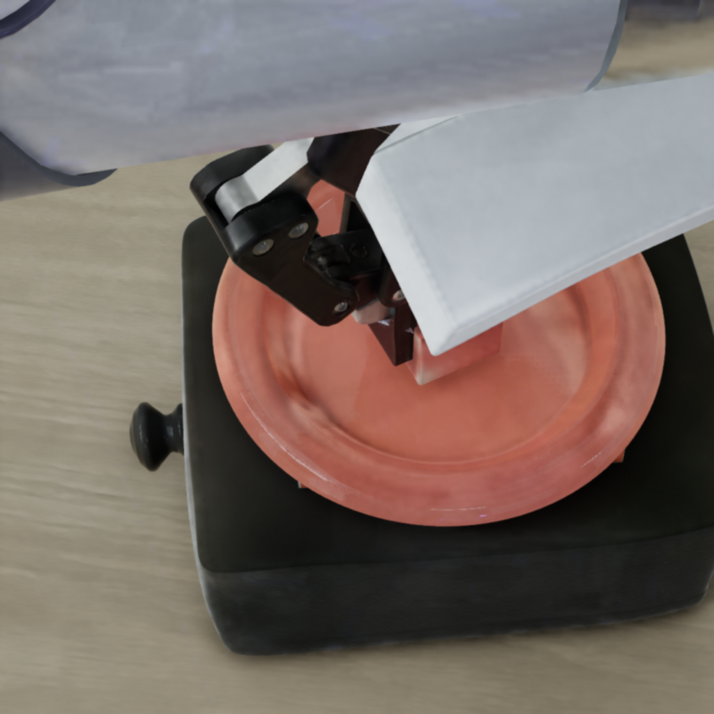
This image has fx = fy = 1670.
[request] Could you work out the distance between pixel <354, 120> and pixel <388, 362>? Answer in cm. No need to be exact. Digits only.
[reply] 30
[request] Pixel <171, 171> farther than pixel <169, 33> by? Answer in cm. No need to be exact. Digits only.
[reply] 48
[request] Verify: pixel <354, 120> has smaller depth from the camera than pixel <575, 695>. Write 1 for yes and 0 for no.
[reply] 1
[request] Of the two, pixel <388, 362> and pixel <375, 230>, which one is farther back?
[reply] pixel <388, 362>
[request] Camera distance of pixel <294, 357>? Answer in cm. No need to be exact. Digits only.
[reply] 52
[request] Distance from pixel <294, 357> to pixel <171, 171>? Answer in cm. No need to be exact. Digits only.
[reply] 17
